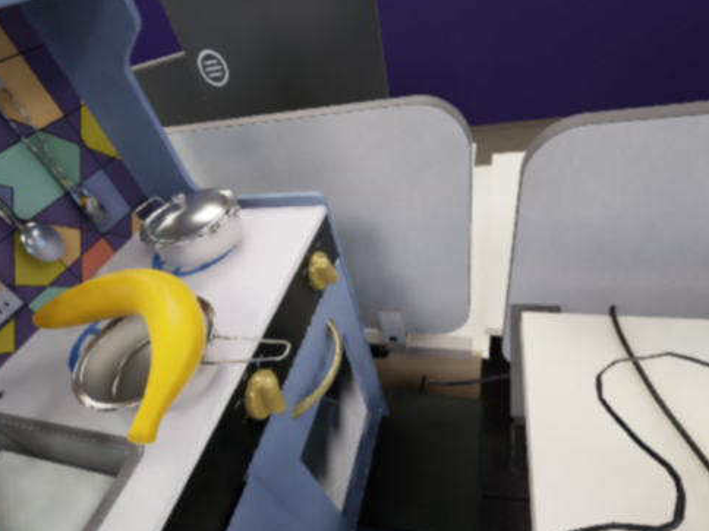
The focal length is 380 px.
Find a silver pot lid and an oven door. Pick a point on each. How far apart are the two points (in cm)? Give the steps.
Silver pot lid: pixel (191, 223), depth ≈ 35.5 cm
Oven door: pixel (321, 391), depth ≈ 37.0 cm
Gap in the image plane ≈ 20.0 cm
Depth gap = 37.0 − 35.5 = 1.5 cm
Total distance = √(gap in the image plane² + depth gap²) = √(20.0² + 1.5²) = 20.1 cm
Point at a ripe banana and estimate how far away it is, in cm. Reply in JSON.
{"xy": [164, 310], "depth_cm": 23.2}
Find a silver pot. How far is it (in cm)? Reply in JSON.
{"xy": [195, 249], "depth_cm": 35.6}
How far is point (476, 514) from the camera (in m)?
0.594
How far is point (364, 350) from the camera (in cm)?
56.6
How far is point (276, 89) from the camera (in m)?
0.634
